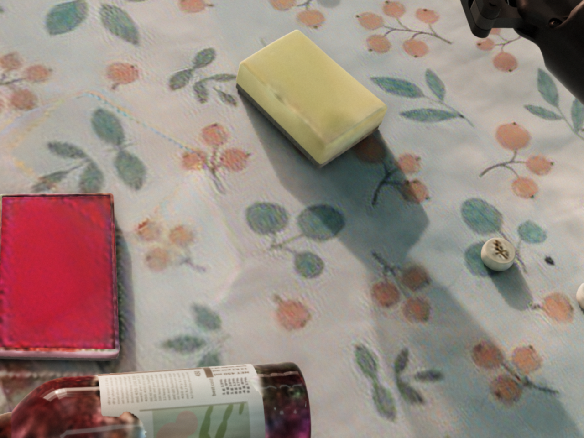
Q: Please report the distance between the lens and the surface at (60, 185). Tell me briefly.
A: Maybe 29.7 inches.
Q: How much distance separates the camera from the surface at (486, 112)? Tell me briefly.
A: The camera is 34.2 inches from the surface at (486, 112).
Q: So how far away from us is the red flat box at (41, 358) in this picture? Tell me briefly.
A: Maybe 26.5 inches.
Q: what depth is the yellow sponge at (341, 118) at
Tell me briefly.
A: Estimated at 31.4 inches.
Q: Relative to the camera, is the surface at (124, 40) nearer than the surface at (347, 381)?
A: No
